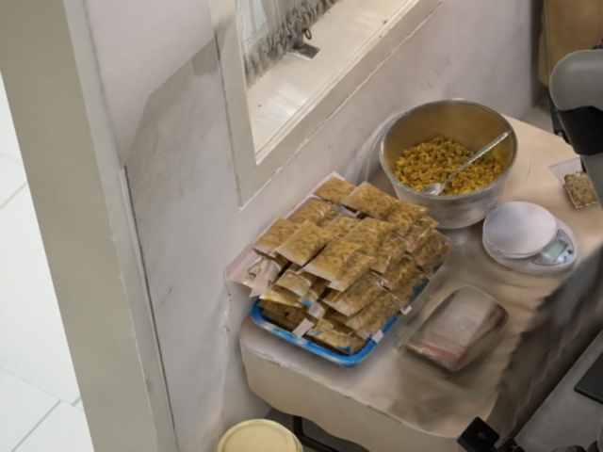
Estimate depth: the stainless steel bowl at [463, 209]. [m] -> 3.28
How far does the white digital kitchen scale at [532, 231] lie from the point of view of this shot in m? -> 3.29
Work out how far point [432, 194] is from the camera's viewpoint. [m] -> 3.34
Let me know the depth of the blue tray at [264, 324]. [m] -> 3.19
